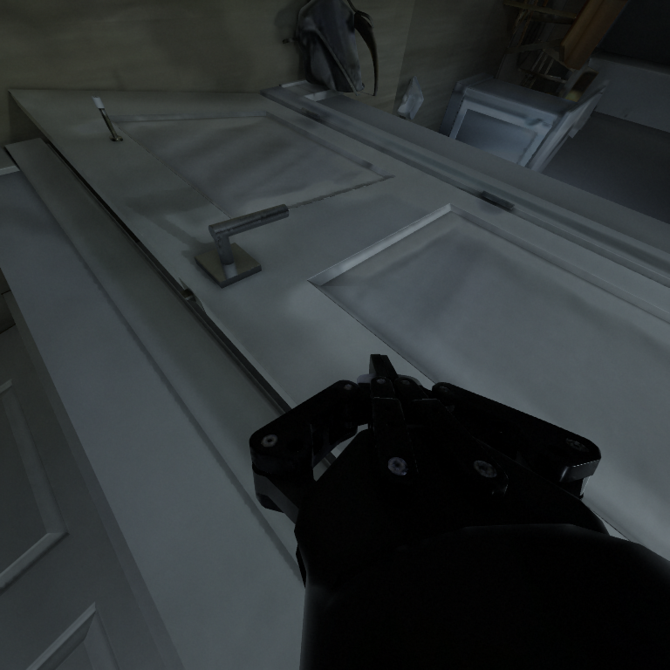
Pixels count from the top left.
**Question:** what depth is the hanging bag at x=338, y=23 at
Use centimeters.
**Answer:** 88.2cm

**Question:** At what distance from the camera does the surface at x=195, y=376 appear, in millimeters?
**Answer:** 340mm

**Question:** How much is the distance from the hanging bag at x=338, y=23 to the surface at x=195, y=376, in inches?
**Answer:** 54.9in

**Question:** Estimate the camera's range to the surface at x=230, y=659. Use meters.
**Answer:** 0.216m

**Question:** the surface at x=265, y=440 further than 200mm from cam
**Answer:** No

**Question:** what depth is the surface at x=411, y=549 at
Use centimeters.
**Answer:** 3.8cm

